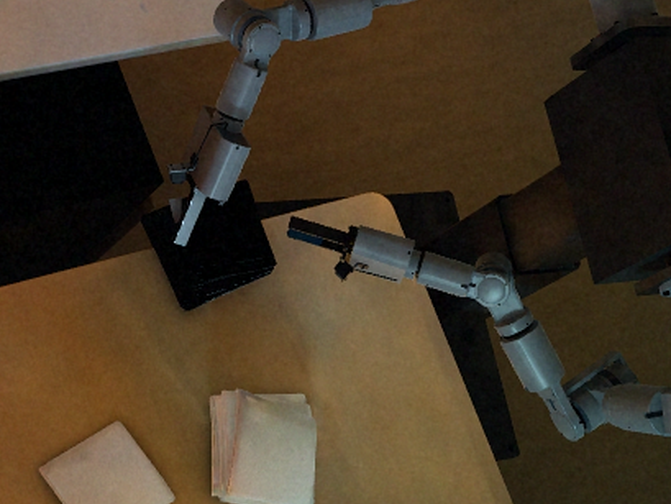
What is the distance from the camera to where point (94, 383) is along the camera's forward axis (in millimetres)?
2469

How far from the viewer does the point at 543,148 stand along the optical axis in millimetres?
4039

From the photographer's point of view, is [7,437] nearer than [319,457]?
Yes

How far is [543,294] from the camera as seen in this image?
3.890 meters

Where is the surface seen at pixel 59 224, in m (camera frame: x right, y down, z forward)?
(-0.450, -0.046, 2.728)

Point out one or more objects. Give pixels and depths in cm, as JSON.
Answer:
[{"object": "folded black towel", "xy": [214, 284], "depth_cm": 252.2}, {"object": "folded white towel", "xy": [112, 493], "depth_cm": 241.0}]

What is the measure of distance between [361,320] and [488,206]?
0.954 feet

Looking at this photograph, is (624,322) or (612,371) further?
(624,322)

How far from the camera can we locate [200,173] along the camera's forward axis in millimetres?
2403

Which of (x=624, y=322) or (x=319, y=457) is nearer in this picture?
(x=319, y=457)

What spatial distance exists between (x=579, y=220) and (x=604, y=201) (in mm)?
66

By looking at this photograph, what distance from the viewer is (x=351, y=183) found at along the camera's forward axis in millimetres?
3736

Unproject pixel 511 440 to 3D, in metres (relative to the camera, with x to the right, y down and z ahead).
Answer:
(0.351, 0.377, 3.354)

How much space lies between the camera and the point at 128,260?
2.565 metres

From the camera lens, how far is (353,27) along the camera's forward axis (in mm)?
2476

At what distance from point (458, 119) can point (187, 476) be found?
5.478 feet

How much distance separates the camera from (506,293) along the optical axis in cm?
259.3

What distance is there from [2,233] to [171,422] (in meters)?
0.423
